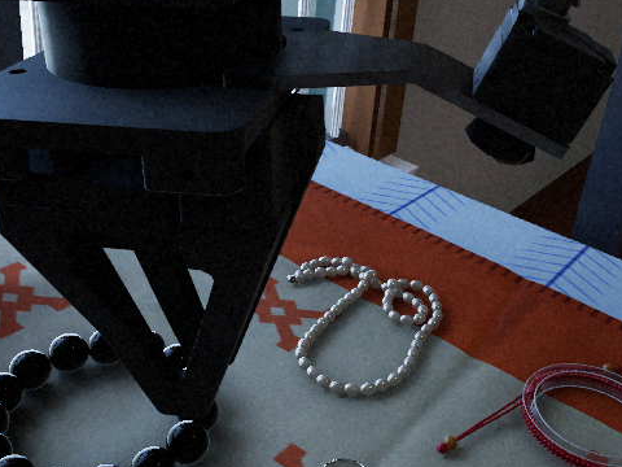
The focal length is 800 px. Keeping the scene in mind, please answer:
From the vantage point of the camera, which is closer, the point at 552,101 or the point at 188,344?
the point at 552,101

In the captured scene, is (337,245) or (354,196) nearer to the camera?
(337,245)

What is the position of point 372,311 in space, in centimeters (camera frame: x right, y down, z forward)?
(3.0, 3.8, 38.8)

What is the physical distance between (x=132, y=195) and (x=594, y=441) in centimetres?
23.1

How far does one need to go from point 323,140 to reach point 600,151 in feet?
1.700

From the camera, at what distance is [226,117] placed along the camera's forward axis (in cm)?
15.6

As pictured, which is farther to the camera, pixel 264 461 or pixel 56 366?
pixel 56 366

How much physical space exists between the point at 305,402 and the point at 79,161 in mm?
171

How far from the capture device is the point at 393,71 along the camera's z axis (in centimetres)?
17.4

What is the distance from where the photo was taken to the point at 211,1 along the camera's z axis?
151 millimetres

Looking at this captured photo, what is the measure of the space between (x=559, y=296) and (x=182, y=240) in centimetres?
28.4

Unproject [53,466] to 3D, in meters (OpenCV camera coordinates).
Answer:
(-0.091, 0.082, 0.291)

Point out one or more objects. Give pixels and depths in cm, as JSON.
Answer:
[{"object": "pearl necklace", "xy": [366, 274], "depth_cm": 40.2}, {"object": "black bead bracelet", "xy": [1, 465], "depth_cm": 27.0}, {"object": "clear bangle", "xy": [599, 380], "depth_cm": 34.6}]

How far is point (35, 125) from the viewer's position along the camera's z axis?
6.14 inches

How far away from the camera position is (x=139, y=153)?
6.07 inches

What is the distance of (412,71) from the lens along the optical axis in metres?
0.175

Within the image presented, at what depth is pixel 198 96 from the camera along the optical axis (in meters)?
0.168

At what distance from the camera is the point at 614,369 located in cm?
35.7
